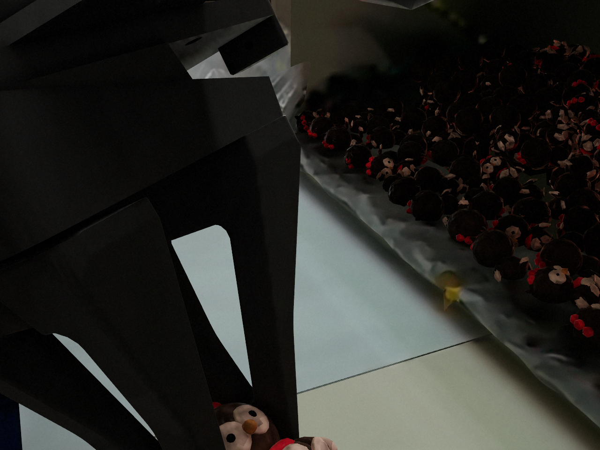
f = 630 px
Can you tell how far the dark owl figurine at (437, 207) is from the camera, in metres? about 0.405 m
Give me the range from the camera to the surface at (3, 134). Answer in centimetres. about 8.6 cm
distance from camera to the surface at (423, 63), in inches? about 23.3 in
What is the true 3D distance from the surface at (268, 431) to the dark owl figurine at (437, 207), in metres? about 0.284 m
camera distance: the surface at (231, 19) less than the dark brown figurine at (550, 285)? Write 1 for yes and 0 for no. 1
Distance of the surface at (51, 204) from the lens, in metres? about 0.089 m
